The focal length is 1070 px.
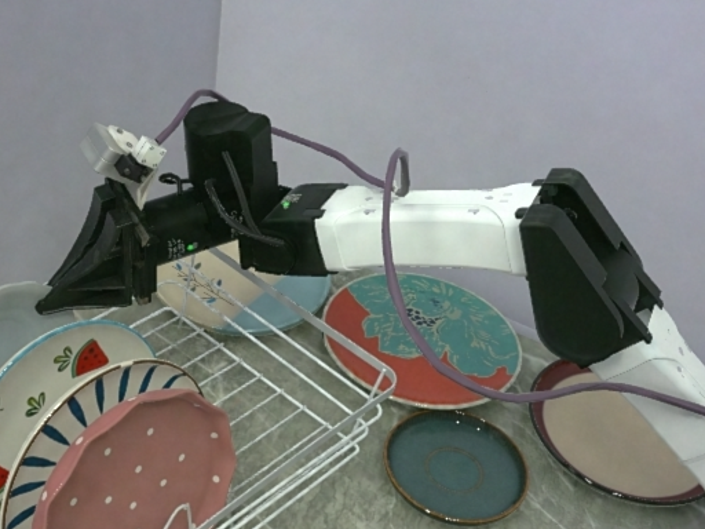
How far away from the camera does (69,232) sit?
1113mm

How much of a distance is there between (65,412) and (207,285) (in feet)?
1.39

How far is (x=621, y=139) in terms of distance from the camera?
111.0cm

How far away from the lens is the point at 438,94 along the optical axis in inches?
46.28

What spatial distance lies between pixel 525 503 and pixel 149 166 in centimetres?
48.9

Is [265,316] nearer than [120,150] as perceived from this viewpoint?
No

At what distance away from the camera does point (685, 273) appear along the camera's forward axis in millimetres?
1162

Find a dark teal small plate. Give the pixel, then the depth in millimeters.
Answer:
[433,458], 1053 millimeters

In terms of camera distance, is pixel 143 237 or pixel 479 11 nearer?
pixel 143 237

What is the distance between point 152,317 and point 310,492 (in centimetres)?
28.1

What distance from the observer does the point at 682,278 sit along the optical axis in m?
1.17

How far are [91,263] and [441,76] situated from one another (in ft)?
1.53

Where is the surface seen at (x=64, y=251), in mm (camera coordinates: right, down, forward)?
(-305, -14, 1117)

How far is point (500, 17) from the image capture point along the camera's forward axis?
3.592 feet

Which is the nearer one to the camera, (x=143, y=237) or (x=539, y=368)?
(x=143, y=237)

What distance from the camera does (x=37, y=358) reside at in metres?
0.82

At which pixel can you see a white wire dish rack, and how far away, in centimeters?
(292,462), 88.1 centimeters

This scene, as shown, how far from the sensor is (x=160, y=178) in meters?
0.93

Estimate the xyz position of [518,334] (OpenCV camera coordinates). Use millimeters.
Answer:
(188, 79, 1228)
